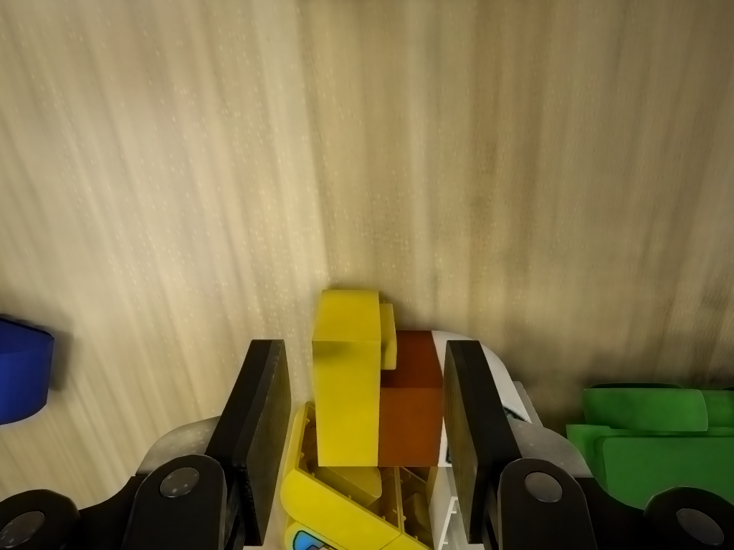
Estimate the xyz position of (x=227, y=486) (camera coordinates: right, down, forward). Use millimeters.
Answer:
(-22, 34, 70)

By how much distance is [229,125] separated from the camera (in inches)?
5.03

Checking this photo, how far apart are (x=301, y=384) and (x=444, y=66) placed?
11.9 centimetres

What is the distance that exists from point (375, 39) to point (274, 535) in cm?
20.8

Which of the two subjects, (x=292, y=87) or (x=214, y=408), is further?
(x=214, y=408)

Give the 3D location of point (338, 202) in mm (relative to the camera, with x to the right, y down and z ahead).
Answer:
(-9, -23, 138)

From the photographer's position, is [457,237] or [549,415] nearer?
[457,237]

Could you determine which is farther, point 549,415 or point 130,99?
point 549,415

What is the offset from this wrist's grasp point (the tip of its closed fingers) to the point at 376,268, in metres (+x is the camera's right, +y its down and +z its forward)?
(0.004, -0.026, 0.037)

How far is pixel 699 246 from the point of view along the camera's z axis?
0.14 metres

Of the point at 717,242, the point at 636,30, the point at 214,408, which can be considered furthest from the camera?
the point at 214,408

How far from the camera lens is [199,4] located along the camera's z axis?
0.12m

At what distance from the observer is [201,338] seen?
15.8 centimetres

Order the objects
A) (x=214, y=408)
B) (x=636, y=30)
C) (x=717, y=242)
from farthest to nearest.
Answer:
1. (x=214, y=408)
2. (x=717, y=242)
3. (x=636, y=30)

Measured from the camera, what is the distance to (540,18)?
4.60 inches

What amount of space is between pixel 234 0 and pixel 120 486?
194mm

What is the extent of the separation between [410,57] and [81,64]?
0.297 ft

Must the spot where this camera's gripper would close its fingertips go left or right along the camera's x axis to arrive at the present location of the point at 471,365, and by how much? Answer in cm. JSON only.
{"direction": "right", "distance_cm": 2.3}

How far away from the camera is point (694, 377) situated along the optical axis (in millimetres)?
167

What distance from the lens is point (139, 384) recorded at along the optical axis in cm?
16.7

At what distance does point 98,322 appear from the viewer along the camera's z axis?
15.5cm

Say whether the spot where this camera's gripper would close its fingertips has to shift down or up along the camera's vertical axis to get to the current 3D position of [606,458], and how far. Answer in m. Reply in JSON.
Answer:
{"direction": "down", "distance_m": 0.032}

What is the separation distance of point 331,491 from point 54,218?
0.411 ft

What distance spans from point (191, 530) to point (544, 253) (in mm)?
127

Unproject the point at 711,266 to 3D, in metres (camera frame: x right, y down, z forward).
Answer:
(0.116, -0.003, 0.147)

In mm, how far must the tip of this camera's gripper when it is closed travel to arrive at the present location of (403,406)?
28

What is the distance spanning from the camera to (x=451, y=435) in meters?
0.10
